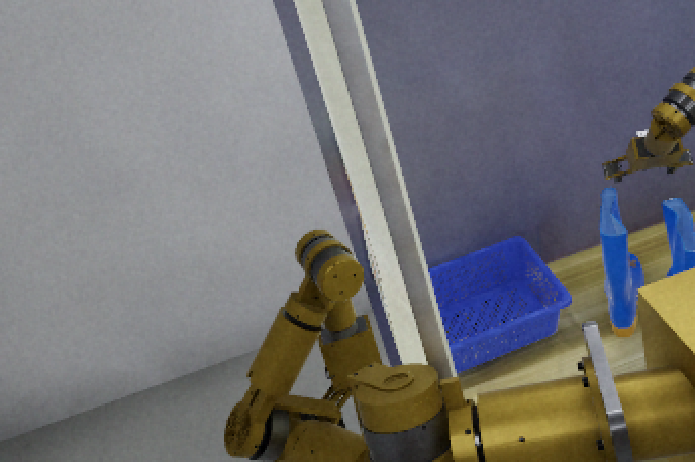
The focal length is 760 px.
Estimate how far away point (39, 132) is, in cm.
235.5
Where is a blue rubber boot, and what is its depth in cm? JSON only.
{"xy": [615, 247], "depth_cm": 140.5}
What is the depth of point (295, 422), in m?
1.063
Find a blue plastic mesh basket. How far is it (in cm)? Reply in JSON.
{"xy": [485, 339], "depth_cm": 150.1}
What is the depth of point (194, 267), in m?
2.679
